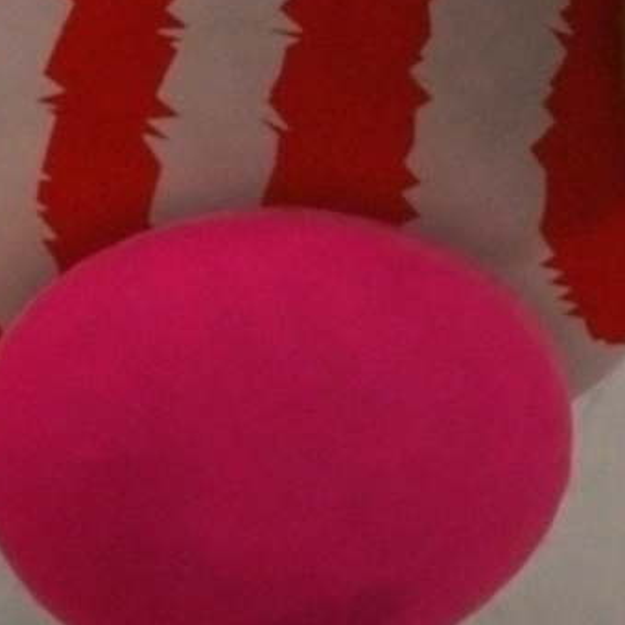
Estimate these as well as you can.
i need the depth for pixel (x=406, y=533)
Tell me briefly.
Roughly 9.9 centimetres.

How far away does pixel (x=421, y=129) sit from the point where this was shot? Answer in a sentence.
I'd say 10.6 centimetres.

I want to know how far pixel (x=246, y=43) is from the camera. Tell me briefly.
Looks like 10.2 centimetres.

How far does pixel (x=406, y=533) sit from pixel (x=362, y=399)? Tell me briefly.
1.3 centimetres

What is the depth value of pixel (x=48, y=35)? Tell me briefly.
10.2 centimetres or so.

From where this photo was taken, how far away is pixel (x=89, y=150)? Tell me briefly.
Roughly 10.3 centimetres from the viewpoint.

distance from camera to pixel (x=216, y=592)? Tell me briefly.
Somewhere near 9.6 centimetres.

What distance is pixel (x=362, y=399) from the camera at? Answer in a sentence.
The camera is 9.2 centimetres from pixel (x=362, y=399).

